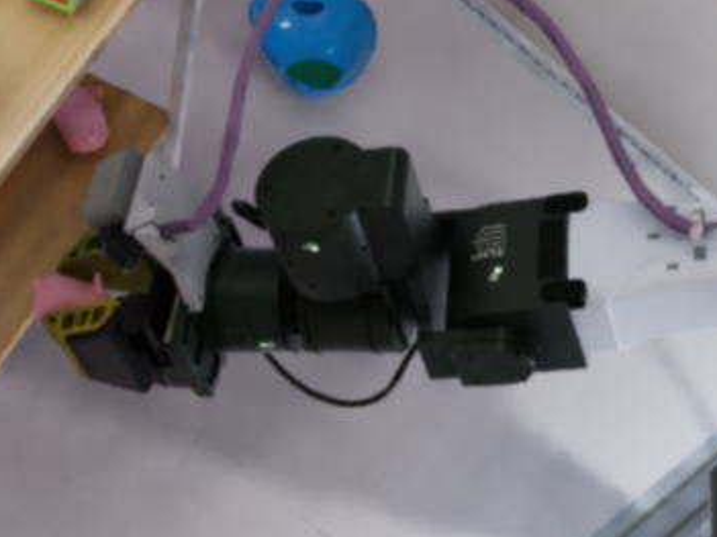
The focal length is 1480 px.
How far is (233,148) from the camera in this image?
0.693 m

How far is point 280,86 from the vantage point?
49.11 inches

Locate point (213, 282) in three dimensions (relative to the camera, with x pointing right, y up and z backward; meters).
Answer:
(-0.076, -0.007, -0.781)

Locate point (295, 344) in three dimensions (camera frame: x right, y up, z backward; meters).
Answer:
(-0.034, -0.040, -0.796)

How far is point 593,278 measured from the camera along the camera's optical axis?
72.6 cm

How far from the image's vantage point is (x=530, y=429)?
1113 millimetres

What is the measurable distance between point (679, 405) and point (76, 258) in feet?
1.685

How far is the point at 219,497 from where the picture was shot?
1035 millimetres

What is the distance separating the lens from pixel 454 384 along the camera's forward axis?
1.122 meters

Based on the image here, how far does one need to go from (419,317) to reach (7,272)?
0.970 feet

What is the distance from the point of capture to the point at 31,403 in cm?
104.6

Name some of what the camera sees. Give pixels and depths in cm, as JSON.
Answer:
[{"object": "blue bowl", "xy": [313, 23], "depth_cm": 127.1}]

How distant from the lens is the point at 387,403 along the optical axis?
1.102 meters
